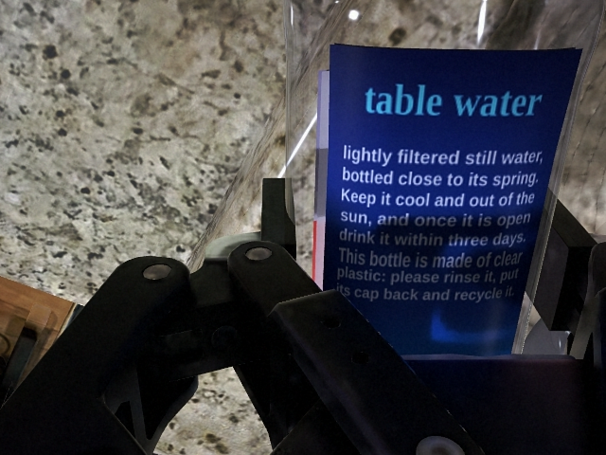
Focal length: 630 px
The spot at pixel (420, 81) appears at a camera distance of 10.9 cm.
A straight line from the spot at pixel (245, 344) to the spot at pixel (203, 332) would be 0.9 cm long.
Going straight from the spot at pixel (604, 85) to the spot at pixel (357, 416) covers 26.6 cm.
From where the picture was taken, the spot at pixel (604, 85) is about 28.9 cm away.
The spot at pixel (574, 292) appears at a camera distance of 13.1 cm.
